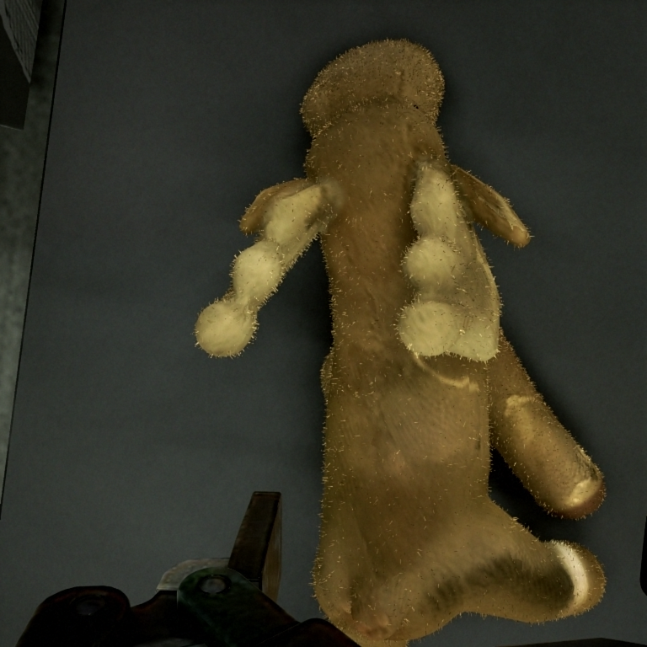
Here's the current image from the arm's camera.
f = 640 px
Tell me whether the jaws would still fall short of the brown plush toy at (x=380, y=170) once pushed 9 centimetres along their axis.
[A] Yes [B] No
B
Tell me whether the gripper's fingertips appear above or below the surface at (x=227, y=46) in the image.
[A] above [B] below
B
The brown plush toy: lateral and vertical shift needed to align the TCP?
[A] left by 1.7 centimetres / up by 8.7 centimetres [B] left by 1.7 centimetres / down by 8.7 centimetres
A
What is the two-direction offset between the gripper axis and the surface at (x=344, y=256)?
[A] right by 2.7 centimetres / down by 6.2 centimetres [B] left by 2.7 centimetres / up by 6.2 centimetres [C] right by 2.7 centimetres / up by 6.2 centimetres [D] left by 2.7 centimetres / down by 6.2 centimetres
B
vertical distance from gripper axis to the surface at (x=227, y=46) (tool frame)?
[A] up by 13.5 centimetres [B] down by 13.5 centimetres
A
